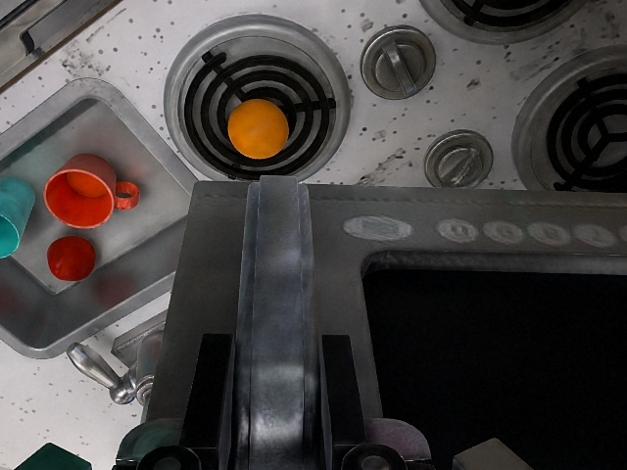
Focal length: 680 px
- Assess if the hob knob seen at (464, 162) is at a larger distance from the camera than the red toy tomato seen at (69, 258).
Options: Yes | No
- No
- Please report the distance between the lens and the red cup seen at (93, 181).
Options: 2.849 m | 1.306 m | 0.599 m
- 0.599 m
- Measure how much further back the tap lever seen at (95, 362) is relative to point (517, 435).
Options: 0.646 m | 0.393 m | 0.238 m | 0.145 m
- 0.393 m
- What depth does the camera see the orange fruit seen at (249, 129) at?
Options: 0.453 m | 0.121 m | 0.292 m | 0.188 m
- 0.453 m
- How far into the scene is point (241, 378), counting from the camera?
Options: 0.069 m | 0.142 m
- 0.142 m
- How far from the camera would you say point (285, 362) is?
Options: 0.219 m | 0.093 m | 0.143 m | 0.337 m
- 0.143 m
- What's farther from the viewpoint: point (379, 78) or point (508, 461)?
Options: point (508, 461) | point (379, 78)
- point (379, 78)
